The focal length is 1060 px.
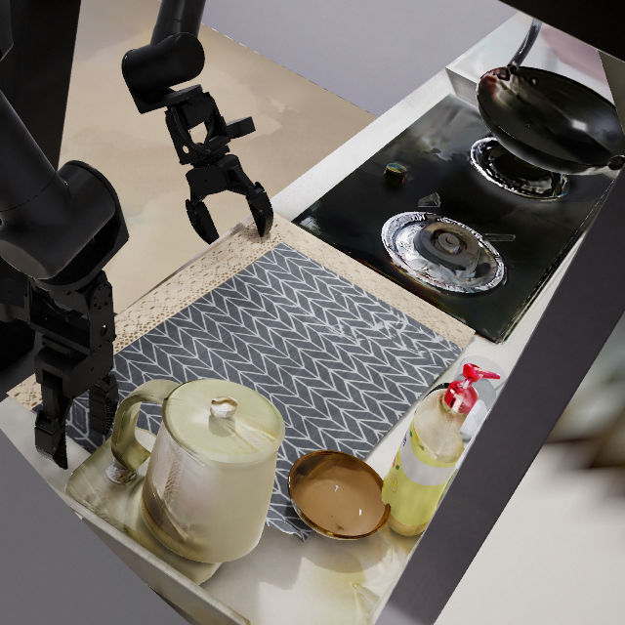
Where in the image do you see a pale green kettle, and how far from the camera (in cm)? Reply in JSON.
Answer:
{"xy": [209, 458], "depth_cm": 113.6}

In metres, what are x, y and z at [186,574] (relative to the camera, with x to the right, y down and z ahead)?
(-0.147, 0.304, 1.227)

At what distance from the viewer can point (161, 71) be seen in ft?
5.569

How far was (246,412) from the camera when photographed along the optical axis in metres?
1.191

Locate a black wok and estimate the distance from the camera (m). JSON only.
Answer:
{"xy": [582, 124], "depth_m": 2.229}

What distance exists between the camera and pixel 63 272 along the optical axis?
1.160 meters

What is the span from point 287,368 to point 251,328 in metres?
0.093

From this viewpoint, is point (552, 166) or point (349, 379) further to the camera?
point (552, 166)

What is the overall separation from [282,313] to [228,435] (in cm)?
52.0

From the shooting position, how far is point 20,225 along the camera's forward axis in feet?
3.557

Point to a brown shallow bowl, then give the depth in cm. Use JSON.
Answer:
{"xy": [334, 520], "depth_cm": 137.6}

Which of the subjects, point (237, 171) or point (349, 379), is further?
point (237, 171)

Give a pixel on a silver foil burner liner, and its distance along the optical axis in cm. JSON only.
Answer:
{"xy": [491, 145], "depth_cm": 223.9}

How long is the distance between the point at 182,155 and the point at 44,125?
23.3 cm

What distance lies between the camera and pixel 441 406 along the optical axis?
4.254 feet

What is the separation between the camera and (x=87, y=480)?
1.290 m

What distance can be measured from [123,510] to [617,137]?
138.0 centimetres

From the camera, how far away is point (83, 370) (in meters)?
1.240

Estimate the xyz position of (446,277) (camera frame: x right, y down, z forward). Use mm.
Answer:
(233, -60, 1838)

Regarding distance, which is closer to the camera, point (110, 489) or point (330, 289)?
point (110, 489)

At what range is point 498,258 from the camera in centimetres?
192.1
